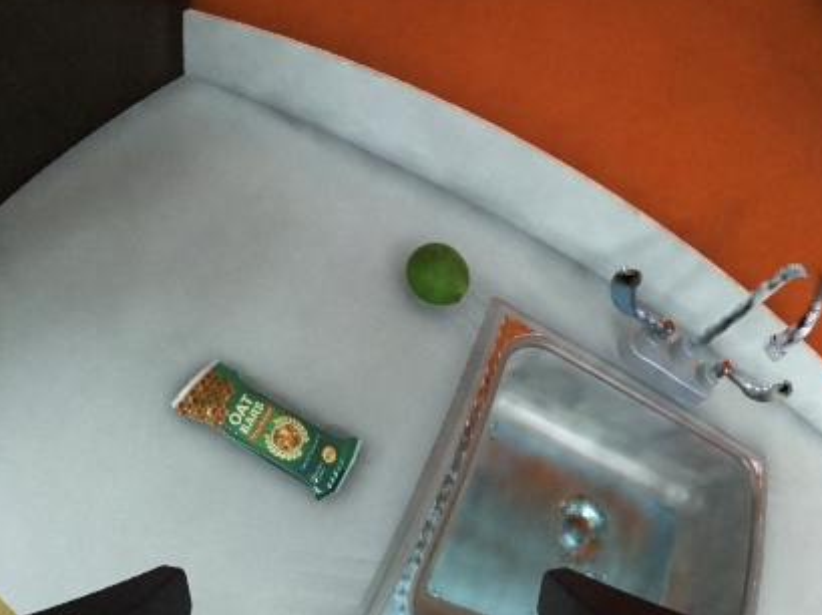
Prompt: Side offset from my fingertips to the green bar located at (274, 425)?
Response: That's 0.068 metres left.

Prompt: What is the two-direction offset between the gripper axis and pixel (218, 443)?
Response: In gripper coordinates, pointing the fingers straight at pixel (218, 443) calls for a shift of 0.114 metres left and 0.052 metres down.

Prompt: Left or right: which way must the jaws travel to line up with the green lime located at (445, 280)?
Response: My answer: right.

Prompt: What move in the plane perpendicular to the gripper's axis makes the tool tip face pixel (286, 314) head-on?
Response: Correction is 0.072 metres left and 0.045 metres up.

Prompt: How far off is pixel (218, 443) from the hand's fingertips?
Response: 0.277 metres in a straight line.

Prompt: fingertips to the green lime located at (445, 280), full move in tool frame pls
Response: It's 0.067 metres right, 0.074 metres up and 0.319 metres forward.

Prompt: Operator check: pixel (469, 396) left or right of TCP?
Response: Should be right.

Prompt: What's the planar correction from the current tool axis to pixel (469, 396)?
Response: Aligning the claw with pixel (469, 396) in the gripper's own frame takes 0.089 metres right and 0.028 metres down.

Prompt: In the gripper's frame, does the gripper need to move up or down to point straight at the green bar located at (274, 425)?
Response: Shift down.

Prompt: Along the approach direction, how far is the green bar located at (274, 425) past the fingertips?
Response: That'd be 0.242 metres.

